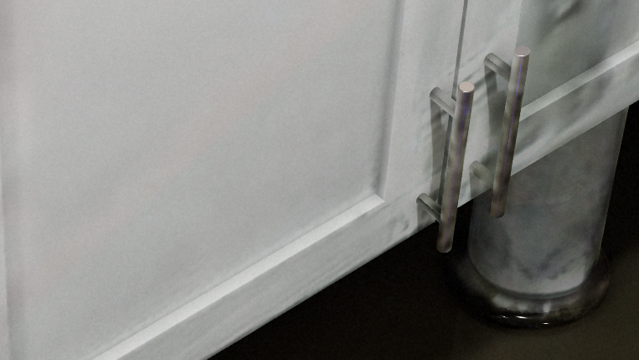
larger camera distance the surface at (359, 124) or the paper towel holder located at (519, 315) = the paper towel holder located at (519, 315)
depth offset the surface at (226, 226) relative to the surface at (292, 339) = -0.67 metres
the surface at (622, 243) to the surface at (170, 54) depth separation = 0.95 metres
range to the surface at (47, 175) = 1.43 metres
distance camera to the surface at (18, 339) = 1.51 metres
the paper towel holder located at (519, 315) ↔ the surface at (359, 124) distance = 0.69 metres
